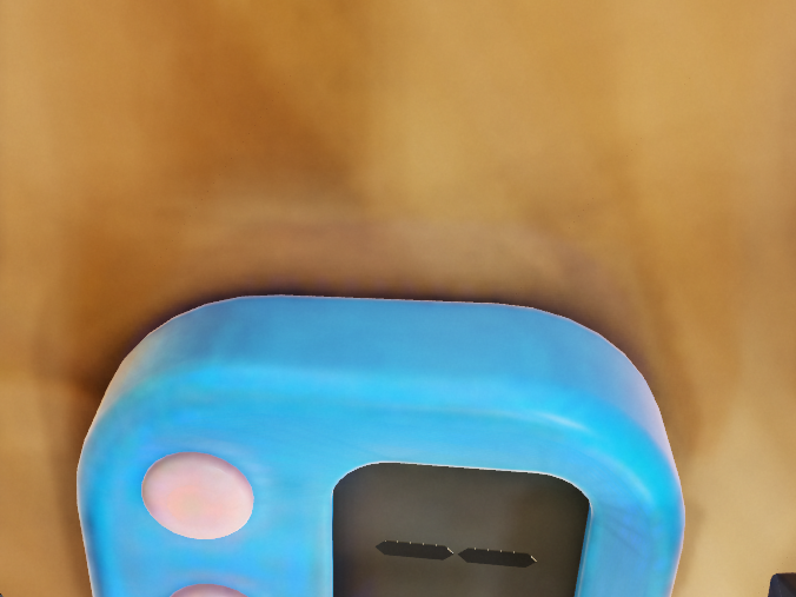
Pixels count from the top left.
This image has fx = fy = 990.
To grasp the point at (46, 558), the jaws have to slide left.
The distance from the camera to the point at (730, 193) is 10 cm.
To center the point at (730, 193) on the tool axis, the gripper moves 3 cm to the right and 5 cm up.
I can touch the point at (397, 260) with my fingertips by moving 0 cm to the right, 4 cm up and 1 cm forward.
